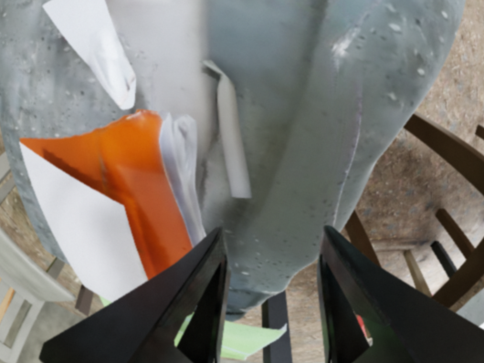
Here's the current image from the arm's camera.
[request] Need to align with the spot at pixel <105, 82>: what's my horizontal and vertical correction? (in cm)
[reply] Roughly 11.4 cm to the left and 6.7 cm up.
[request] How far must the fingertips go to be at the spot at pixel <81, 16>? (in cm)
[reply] Around 19.5 cm to the spot at pixel <81, 16>.
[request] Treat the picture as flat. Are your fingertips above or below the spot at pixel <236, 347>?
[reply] In the picture, the fingertips are above the spot at pixel <236, 347>.
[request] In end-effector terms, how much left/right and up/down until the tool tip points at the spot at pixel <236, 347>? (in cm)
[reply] The offset is 4.6 cm to the left and 30.9 cm down.
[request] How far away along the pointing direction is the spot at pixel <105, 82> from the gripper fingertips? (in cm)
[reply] 6.7 cm along the approach axis.
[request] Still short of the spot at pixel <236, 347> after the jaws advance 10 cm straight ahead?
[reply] No.
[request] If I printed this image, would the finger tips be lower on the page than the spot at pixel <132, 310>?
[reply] No.
